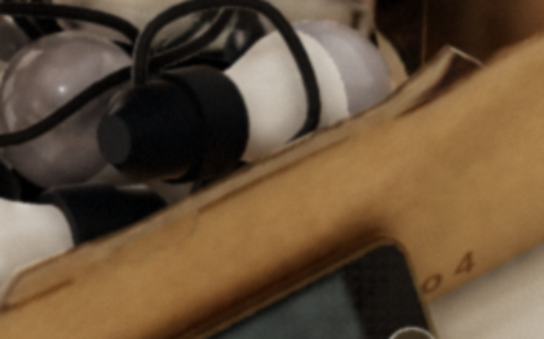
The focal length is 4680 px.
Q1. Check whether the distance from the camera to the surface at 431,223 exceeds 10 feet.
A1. no

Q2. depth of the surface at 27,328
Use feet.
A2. 5.4 feet

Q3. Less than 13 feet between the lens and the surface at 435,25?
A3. yes

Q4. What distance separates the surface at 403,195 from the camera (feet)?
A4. 5.7 feet

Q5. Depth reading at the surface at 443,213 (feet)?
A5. 5.8 feet

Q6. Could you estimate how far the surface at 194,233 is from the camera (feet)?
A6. 5.5 feet

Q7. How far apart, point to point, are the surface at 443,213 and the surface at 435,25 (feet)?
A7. 0.4 feet

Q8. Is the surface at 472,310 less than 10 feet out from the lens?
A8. yes

